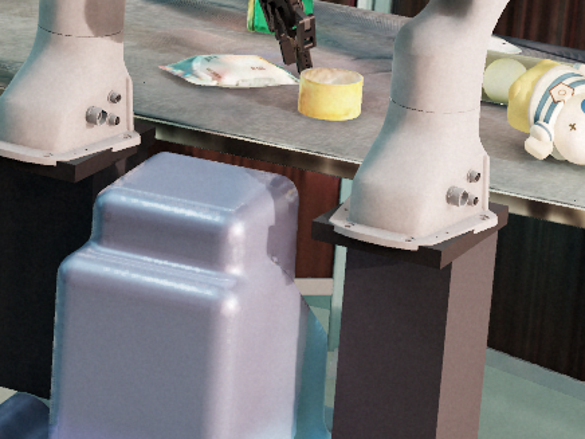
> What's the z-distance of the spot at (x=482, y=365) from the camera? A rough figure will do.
Around 3.6 m.
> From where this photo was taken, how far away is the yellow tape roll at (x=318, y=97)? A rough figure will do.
Around 3.9 m.
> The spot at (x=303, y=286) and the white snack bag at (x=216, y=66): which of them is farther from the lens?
The spot at (x=303, y=286).
